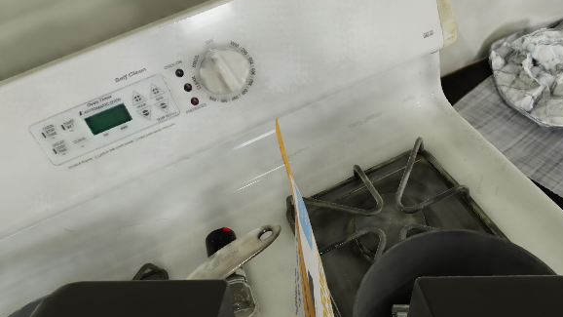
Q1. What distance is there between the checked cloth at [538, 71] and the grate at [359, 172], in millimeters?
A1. 524 mm

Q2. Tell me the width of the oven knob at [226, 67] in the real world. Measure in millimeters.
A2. 56 mm

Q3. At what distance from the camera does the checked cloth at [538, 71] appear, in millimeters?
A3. 880 mm

